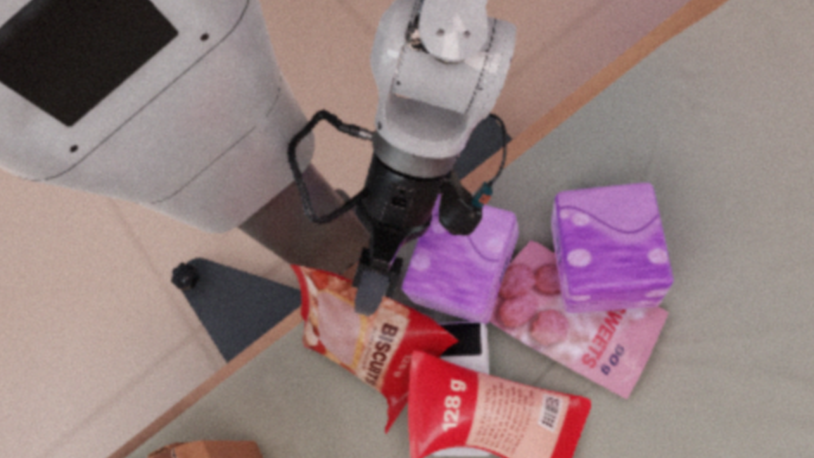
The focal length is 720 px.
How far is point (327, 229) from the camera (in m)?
0.847
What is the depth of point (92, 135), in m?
0.451
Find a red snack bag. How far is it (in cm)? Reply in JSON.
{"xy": [543, 420], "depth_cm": 73.5}
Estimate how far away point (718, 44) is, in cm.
81.8
